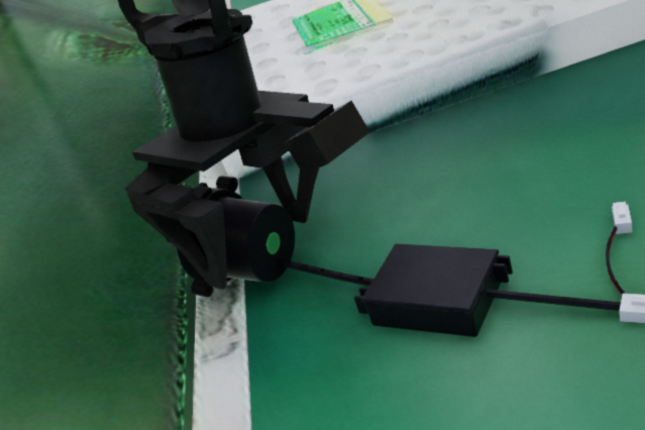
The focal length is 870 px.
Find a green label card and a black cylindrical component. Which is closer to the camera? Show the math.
Green label card: pixel (346, 12), depth: about 88.3 cm
Black cylindrical component: pixel (264, 247), depth: about 59.6 cm
Depths: 59.6 < 88.3
Closer: black cylindrical component
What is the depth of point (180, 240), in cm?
57.0
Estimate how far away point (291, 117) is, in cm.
50.9
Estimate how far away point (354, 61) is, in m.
0.79
